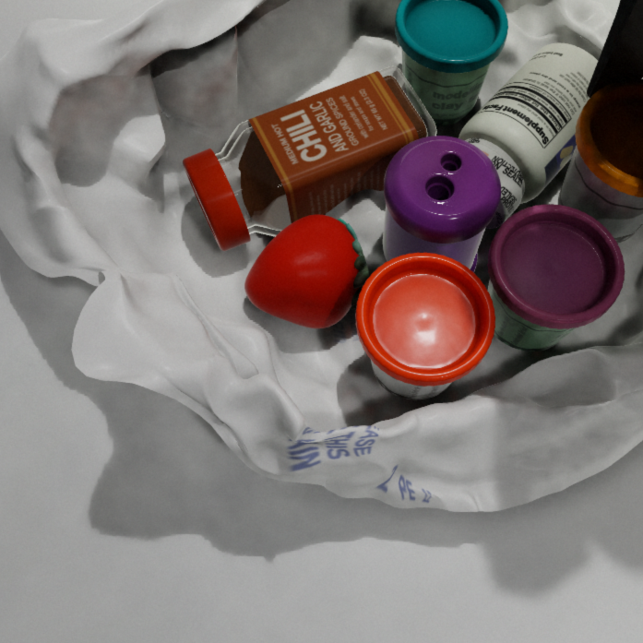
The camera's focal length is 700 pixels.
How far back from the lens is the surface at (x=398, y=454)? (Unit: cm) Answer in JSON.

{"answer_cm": 24.3}

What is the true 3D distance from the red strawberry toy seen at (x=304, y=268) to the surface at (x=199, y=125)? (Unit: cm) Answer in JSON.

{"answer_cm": 10.8}

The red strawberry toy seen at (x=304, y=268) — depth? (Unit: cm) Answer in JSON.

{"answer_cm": 27.4}

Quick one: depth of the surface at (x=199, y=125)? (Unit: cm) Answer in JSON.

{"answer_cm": 33.4}

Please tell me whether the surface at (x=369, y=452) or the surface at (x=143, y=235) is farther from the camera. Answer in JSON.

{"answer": "surface at (x=143, y=235)"}

